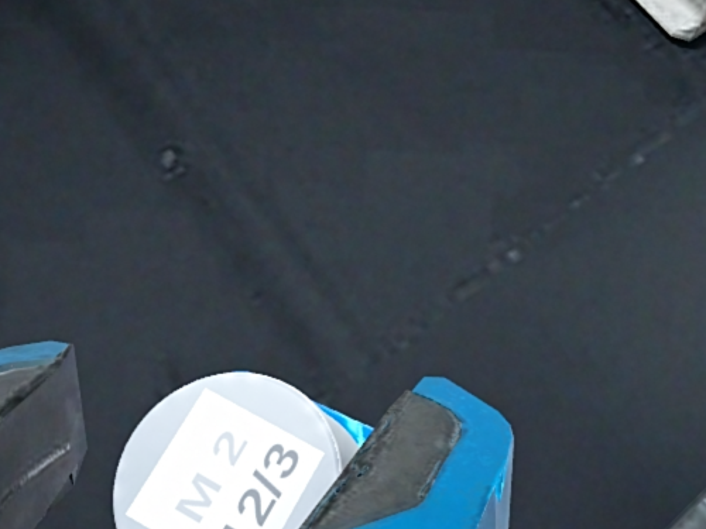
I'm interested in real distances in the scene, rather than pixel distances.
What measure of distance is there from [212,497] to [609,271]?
0.912 ft

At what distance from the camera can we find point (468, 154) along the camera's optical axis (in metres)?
0.458

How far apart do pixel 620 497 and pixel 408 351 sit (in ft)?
0.317

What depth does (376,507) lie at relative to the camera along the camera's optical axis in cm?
14.3

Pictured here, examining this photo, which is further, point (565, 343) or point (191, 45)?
point (191, 45)

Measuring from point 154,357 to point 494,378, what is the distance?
126 mm

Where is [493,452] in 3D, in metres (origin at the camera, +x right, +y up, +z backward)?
(0.021, -0.028, -0.159)

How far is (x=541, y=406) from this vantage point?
406mm

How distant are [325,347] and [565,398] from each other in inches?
3.66

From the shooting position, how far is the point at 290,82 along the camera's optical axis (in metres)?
0.475

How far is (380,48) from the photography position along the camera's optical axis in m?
0.483

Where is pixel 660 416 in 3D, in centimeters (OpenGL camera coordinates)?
(11.7, -5.8, -40.3)

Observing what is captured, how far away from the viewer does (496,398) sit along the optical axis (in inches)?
16.04

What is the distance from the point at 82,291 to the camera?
43.0cm

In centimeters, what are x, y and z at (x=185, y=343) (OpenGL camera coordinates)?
(-6.1, -3.0, -41.9)

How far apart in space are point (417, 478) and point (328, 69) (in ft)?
1.136

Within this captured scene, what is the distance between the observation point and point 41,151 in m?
0.459

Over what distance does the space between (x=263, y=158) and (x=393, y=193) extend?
54 millimetres

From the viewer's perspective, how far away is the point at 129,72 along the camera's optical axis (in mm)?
474
